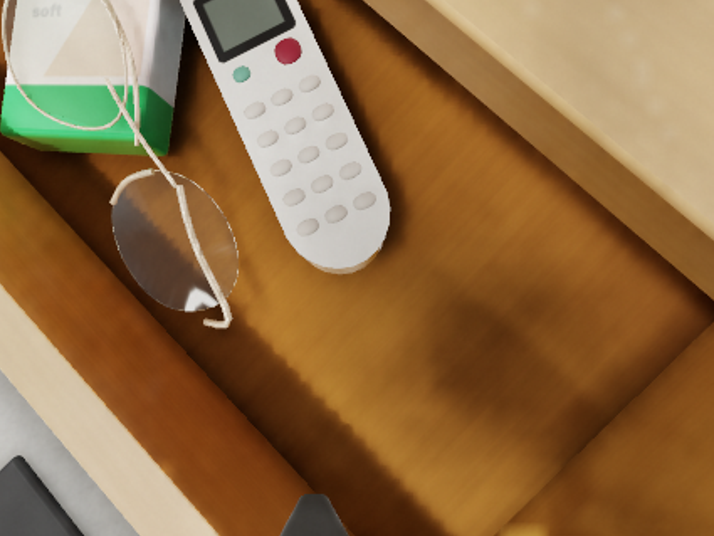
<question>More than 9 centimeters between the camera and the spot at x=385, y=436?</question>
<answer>Yes.</answer>
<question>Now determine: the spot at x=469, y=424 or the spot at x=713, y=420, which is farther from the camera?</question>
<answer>The spot at x=469, y=424.</answer>
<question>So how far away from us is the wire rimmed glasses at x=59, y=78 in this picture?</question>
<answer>14.3 centimeters.</answer>
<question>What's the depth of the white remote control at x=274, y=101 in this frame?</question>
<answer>14.8 centimeters.</answer>
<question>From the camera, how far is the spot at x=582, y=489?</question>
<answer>14.5 centimeters.</answer>
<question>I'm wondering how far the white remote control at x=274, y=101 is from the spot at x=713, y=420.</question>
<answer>17.1 centimeters.</answer>
